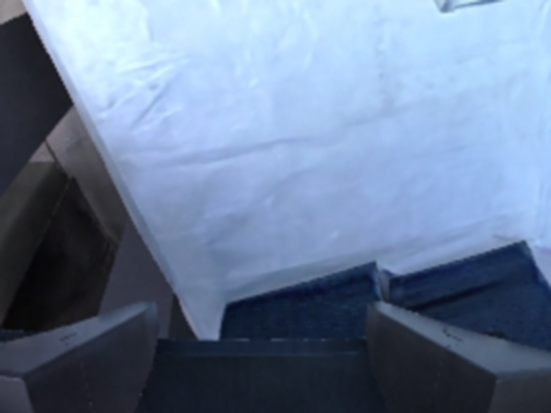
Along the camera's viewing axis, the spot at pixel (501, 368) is 8 cm out.
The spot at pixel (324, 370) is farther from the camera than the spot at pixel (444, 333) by 4 cm.
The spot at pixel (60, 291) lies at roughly 108 cm from the camera.
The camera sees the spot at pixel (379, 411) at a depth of 16 cm.
